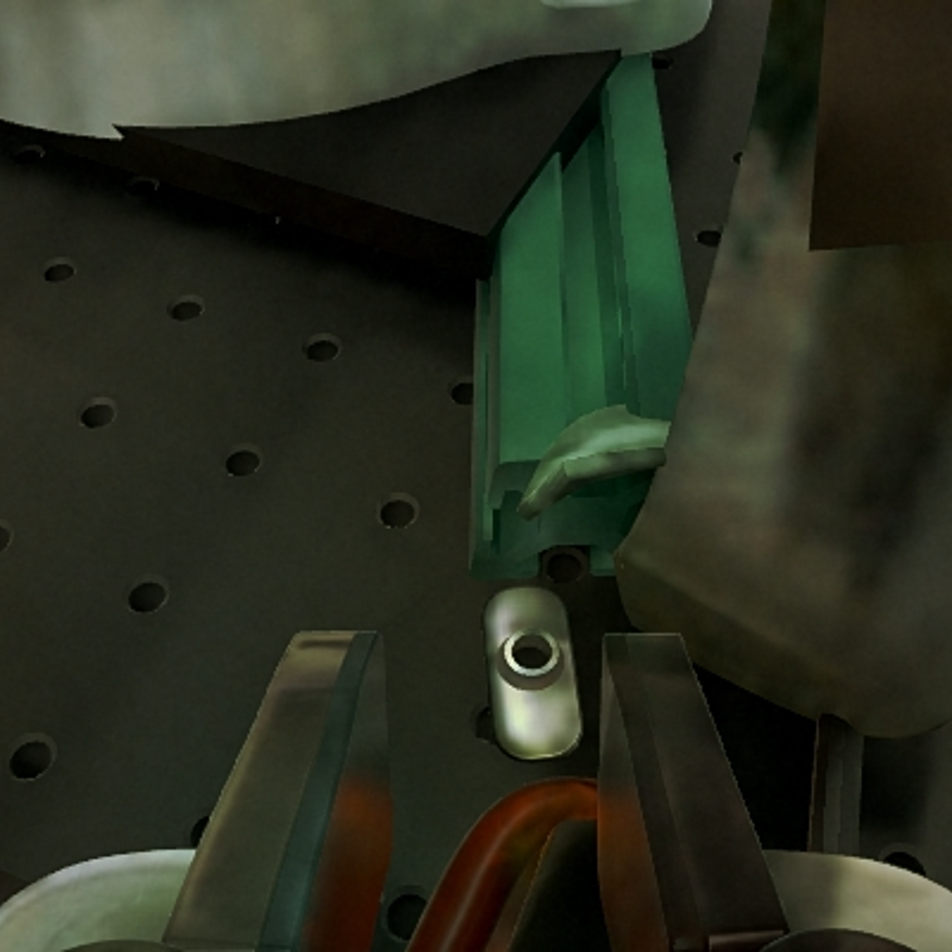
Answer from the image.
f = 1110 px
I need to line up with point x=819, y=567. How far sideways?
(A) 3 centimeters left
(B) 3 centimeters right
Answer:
B
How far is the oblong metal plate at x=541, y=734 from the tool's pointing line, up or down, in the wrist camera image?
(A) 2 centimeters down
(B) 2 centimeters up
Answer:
A
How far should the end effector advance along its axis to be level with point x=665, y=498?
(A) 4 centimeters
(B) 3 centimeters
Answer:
B
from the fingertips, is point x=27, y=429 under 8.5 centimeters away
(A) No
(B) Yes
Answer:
A
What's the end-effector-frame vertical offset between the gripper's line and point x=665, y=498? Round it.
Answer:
1 centimeter up.
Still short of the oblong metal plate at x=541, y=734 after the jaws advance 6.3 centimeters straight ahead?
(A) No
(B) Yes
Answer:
A
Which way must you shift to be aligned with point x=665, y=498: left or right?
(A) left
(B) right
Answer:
B
